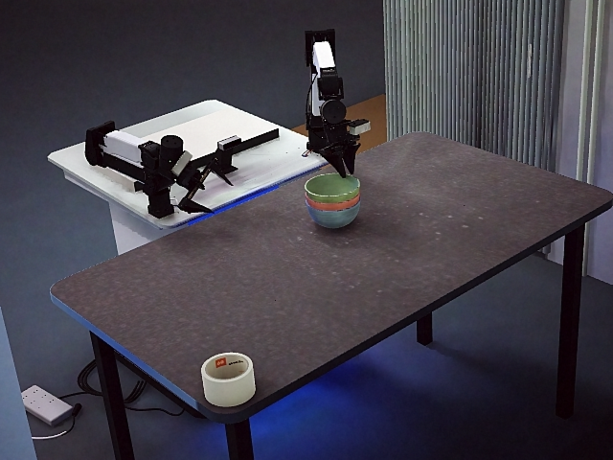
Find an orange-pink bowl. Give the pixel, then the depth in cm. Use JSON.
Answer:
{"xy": [348, 203], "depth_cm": 260.9}

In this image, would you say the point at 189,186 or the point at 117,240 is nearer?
the point at 189,186

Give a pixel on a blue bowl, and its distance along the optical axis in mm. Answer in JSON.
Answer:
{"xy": [334, 221], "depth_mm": 2627}

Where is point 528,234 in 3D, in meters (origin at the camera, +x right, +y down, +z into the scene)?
(0.573, 0.011, 2.570)

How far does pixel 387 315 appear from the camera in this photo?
7.453 feet

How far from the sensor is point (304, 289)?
2.40m

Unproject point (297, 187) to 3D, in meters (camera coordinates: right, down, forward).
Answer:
(-0.027, -0.125, 2.929)

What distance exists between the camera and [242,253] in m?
2.59

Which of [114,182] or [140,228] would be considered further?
[140,228]

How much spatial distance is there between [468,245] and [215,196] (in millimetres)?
785

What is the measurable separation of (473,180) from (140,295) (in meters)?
1.04

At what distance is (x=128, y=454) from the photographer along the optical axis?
2.72 metres

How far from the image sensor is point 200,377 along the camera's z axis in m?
2.11

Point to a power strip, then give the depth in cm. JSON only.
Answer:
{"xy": [48, 409], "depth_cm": 325.3}

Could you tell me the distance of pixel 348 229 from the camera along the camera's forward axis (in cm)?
266.6

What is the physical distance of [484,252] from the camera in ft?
8.21

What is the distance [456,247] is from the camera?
2.53 metres

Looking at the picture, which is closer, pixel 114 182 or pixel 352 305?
pixel 352 305

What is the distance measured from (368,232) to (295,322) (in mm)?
462

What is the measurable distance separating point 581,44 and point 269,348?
74.16 inches
